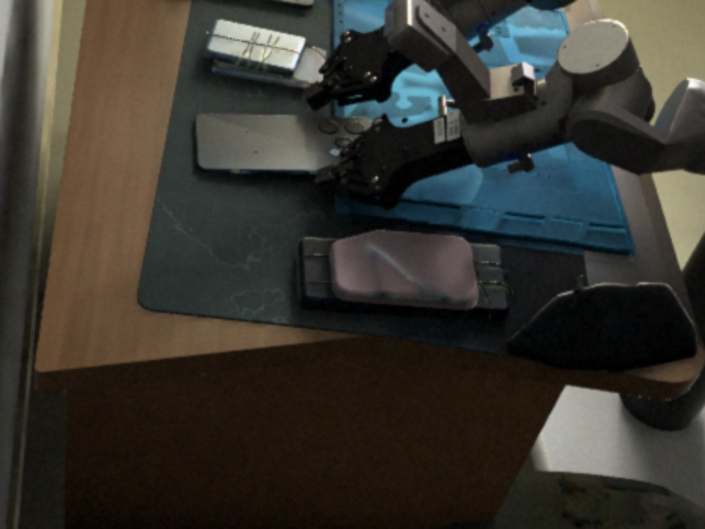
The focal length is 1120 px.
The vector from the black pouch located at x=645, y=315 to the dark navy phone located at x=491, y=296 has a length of 144 mm.
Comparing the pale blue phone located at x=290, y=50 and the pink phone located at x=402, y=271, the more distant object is the pale blue phone.
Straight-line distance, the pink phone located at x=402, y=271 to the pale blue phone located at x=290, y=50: 307 mm.
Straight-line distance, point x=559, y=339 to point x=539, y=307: 46 mm.
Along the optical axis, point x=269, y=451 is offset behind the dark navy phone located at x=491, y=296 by 162 mm.
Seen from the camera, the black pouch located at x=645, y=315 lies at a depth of 976 mm.
